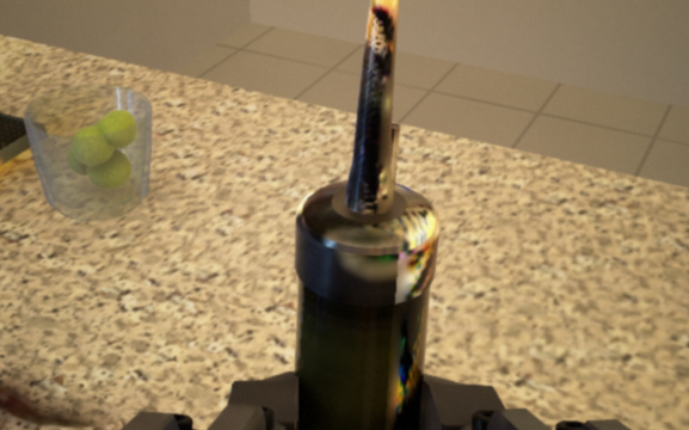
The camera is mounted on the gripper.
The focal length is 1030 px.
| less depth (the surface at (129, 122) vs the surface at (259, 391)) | The surface at (259, 391) |
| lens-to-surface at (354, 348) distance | 196 millimetres |
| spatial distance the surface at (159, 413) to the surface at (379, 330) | 56 millimetres |
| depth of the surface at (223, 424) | 145 millimetres |
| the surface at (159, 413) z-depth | 149 millimetres |
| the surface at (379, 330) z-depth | 194 millimetres |
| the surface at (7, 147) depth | 785 millimetres |
